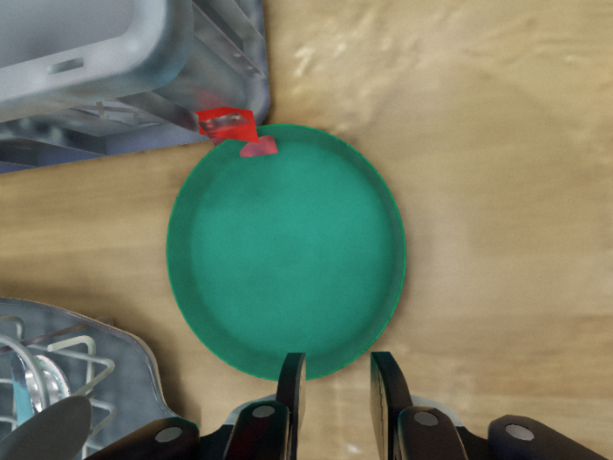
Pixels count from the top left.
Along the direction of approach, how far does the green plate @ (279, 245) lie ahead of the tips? 13.2 centimeters
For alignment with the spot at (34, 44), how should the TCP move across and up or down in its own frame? 28.8 centimeters to the left and 23.3 centimeters up
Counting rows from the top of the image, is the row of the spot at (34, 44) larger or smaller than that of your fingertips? smaller
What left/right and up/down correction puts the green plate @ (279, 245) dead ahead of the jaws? 4.2 centimeters to the left and 4.2 centimeters up
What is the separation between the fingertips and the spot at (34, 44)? 41.5 centimeters
